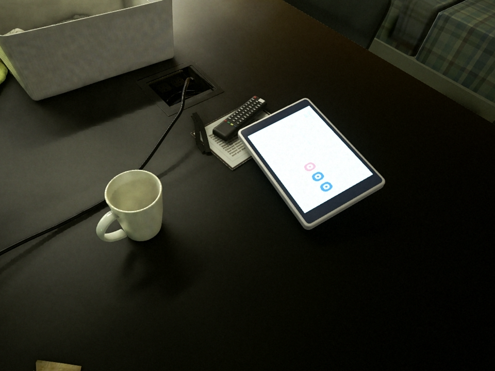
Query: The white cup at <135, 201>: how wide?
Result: Approximately 80 millimetres.
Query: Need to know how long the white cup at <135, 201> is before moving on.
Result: Approximately 115 millimetres.
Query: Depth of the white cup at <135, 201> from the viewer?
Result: Approximately 596 millimetres.
